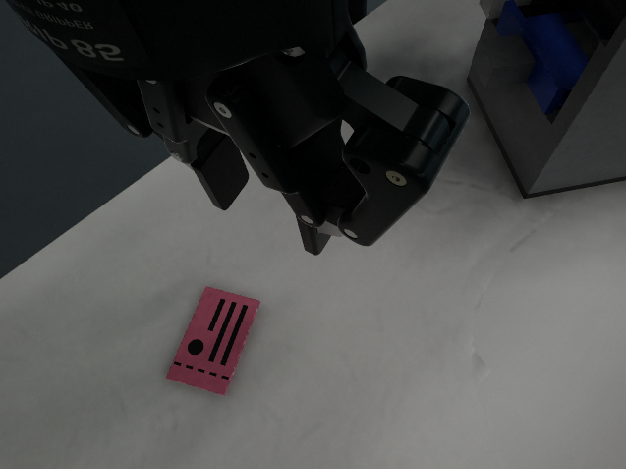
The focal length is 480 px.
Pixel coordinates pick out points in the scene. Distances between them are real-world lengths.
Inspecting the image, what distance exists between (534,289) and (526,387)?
0.06 m

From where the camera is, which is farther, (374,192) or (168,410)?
(168,410)

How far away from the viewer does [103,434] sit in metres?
0.25

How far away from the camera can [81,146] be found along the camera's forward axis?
1.32 meters

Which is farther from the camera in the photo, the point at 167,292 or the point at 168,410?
the point at 167,292

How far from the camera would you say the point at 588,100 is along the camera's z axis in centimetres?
23.7

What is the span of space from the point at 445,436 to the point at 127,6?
0.788ft

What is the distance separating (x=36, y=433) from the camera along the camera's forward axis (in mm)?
255

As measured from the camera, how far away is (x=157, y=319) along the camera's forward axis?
284mm

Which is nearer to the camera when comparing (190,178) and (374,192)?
(374,192)

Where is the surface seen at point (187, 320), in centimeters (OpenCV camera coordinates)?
(-7.3, 5.0, 28.3)

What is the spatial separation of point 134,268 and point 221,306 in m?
0.06

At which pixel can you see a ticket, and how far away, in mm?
(207, 340), 273 mm

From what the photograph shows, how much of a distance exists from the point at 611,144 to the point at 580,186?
0.141ft

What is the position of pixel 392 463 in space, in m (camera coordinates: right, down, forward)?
(0.040, 0.116, 0.242)

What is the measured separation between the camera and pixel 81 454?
0.818 ft

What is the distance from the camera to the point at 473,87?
35.9 centimetres

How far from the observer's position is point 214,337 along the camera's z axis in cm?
27.4
